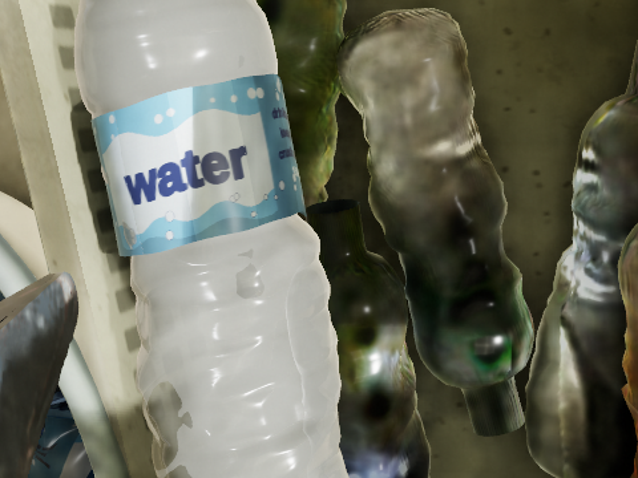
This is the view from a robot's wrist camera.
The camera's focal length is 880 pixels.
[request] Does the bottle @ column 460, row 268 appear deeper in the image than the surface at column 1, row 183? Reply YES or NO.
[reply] NO.
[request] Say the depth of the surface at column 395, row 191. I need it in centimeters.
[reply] 42.3 cm.
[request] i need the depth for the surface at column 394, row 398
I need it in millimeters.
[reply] 432 mm.
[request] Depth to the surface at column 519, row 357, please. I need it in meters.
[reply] 0.435 m.
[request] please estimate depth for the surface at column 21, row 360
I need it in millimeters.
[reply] 107 mm.
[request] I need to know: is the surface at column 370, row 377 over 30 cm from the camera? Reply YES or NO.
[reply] YES.
